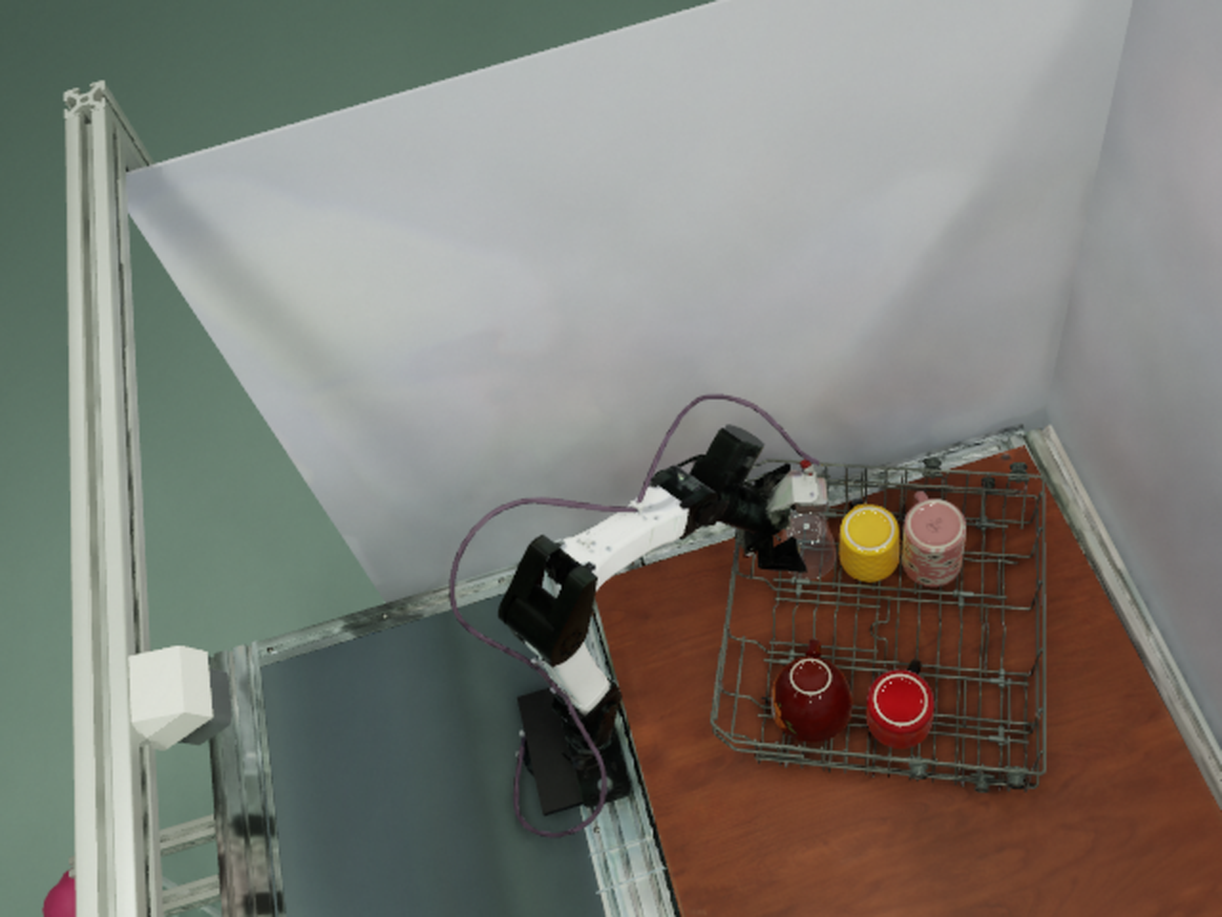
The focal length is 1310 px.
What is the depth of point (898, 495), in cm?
200.7
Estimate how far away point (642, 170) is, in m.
1.442
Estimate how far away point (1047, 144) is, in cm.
156.1
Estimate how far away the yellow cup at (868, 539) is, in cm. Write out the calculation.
Physical size ~ 11.8 cm
Opposite edges: (868, 504), (868, 582)
Size in the image = 582 - 504 = 78 px
Distance = focal length * physical size / size in the image = 1310 * 11.8 / 78 = 198.2 cm
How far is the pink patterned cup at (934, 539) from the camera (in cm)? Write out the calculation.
Physical size ~ 8.3 cm
Opposite edges: (903, 535), (964, 544)
Size in the image = sqrt((964 - 903)**2 + (544 - 535)**2) = 62 px
Distance = focal length * physical size / size in the image = 1310 * 8.3 / 62 = 175.4 cm
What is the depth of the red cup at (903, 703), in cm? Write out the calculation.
Physical size ~ 8.6 cm
Opposite edges: (866, 703), (933, 703)
Size in the image = 933 - 866 = 67 px
Distance = focal length * physical size / size in the image = 1310 * 8.6 / 67 = 168.1 cm
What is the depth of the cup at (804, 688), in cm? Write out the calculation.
Physical size ~ 11.5 cm
Opposite edges: (783, 667), (843, 727)
Size in the image = sqrt((843 - 783)**2 + (727 - 667)**2) = 85 px
Distance = focal length * physical size / size in the image = 1310 * 11.5 / 85 = 177.2 cm
